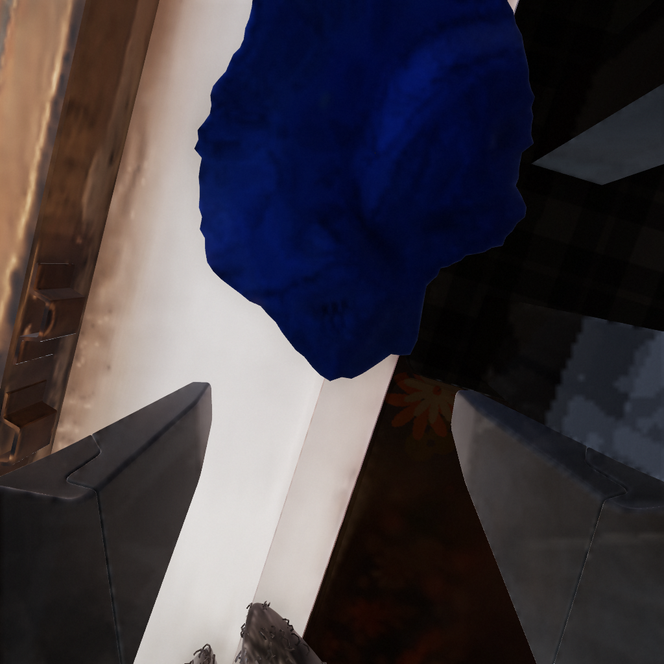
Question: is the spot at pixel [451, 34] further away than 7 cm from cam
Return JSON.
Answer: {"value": true}

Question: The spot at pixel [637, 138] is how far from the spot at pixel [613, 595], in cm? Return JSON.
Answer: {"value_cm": 79}

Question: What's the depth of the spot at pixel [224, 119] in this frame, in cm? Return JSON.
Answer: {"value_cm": 15}

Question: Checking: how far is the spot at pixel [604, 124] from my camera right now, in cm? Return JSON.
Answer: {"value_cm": 67}

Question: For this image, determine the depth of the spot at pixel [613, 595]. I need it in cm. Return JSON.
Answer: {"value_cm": 6}

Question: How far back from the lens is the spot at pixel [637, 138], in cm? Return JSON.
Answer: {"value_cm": 68}

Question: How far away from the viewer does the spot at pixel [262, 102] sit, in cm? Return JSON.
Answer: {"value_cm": 13}

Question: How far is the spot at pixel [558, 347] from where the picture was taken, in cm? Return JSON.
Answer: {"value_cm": 59}

